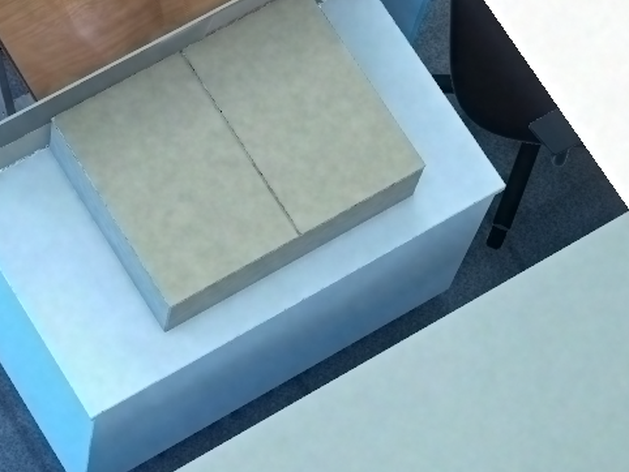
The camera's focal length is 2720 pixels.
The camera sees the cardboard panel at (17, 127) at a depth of 4.42 meters.
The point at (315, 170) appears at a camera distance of 4.52 meters.
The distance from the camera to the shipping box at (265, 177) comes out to 4.50 meters.
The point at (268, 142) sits 4.52 meters from the camera.
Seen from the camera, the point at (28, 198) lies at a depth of 4.59 meters.
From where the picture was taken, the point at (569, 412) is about 4.41 meters away.
